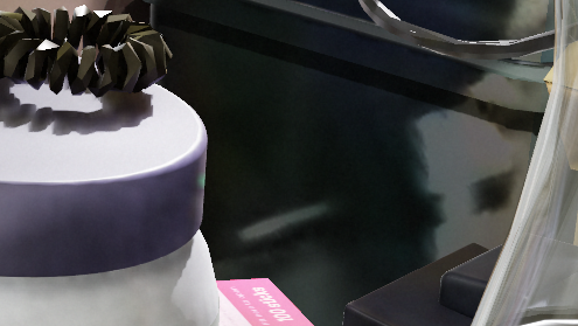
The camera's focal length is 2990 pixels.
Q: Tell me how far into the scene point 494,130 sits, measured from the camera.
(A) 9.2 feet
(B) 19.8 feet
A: (A) 9.2 feet
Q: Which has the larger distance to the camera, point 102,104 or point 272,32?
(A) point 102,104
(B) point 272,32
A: (B) point 272,32
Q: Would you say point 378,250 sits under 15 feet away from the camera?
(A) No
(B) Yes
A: (B) Yes
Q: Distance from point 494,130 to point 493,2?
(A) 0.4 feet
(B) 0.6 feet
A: (A) 0.4 feet
